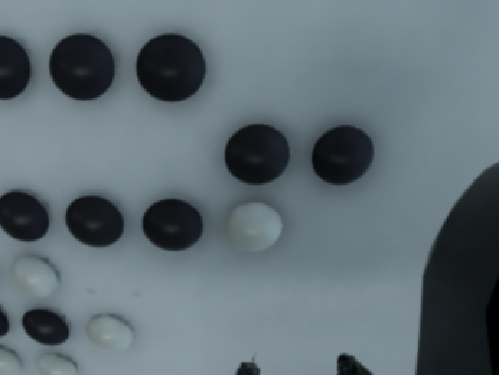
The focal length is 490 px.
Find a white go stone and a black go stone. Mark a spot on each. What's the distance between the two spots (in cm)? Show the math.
White go stone: pixel (257, 222), depth ≈ 13.9 cm
Black go stone: pixel (43, 325), depth ≈ 15.6 cm
Offset across the image ≈ 8.4 cm
Depth offset = 15.6 - 13.9 = 1.7 cm
Total distance = √(offset across the image² + depth offset²) = √(8.4² + 1.7²) = 8.6 cm
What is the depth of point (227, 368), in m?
0.169
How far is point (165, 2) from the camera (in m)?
0.122
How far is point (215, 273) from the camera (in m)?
0.152
